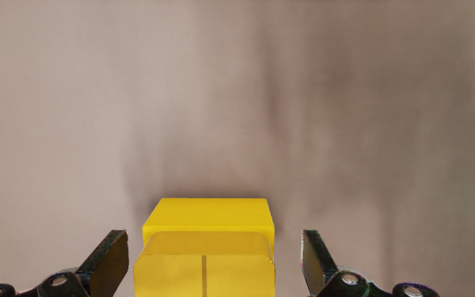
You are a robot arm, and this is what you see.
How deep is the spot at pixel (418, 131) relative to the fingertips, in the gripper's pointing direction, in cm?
Close to 1.9 cm.
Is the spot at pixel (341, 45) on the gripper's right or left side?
My answer: right.
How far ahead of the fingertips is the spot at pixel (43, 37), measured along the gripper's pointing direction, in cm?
Approx. 2.0 cm.
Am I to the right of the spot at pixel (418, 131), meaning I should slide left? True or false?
False.
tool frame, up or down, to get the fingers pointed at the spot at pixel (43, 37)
It's up in the gripper's frame.
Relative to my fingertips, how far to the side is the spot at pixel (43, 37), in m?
My estimate is 0.093 m left.
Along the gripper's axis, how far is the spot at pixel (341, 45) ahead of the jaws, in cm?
Approximately 2.0 cm.
